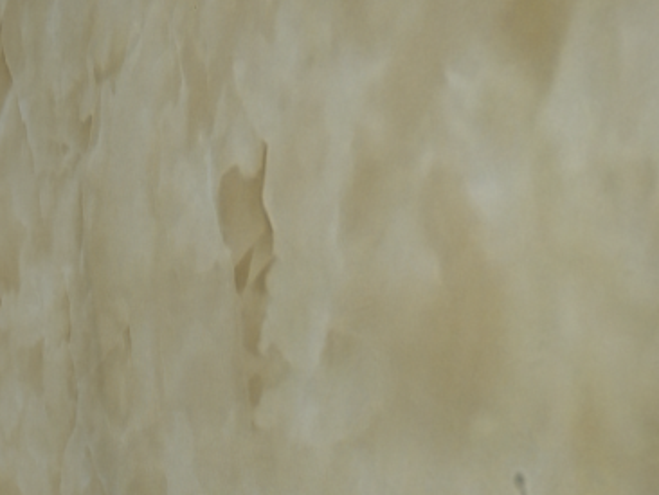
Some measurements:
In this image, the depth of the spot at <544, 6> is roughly 21 centimetres.
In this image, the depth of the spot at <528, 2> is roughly 21 centimetres.
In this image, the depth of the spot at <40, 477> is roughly 38 centimetres.
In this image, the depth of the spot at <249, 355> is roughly 28 centimetres.
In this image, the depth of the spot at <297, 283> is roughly 27 centimetres.
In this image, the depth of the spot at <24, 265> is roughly 40 centimetres.
